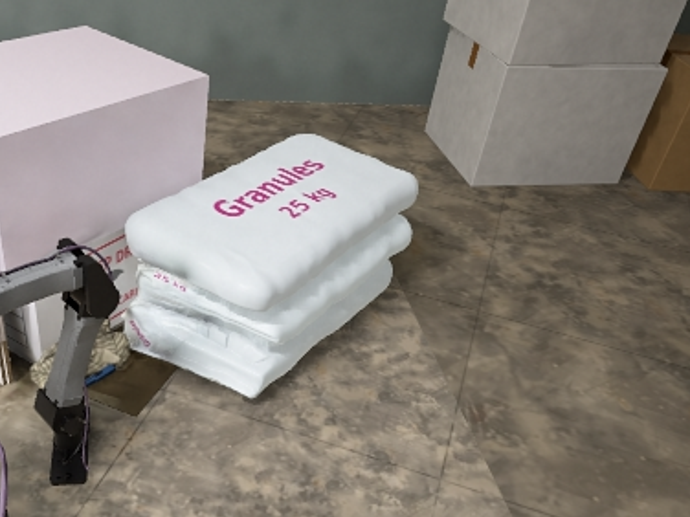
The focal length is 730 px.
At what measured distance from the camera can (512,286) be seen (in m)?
2.127

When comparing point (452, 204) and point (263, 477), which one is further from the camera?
point (452, 204)

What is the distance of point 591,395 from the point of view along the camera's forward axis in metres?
1.792

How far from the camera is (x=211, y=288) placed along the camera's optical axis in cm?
144.8

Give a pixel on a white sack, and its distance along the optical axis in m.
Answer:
(300, 204), 1.682 m

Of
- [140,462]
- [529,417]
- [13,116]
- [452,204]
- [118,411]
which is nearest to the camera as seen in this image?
[13,116]

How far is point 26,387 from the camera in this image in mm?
1499

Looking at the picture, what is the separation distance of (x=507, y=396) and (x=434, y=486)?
0.357m

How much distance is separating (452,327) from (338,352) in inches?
13.23

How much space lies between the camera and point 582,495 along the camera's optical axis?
4.992 feet

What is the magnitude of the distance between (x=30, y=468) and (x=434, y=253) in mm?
1303

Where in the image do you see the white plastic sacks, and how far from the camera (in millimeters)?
[228,349], 1572 millimeters

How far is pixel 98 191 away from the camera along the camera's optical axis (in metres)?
1.462

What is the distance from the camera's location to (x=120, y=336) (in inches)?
62.71

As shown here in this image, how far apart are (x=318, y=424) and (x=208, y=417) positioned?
0.783 feet

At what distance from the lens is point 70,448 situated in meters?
1.355

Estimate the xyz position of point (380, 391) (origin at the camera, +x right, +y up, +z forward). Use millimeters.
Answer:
(82, -307, 1678)

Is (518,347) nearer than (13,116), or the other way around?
(13,116)

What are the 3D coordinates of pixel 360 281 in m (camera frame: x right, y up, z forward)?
(0.035, -0.056, 1.733)
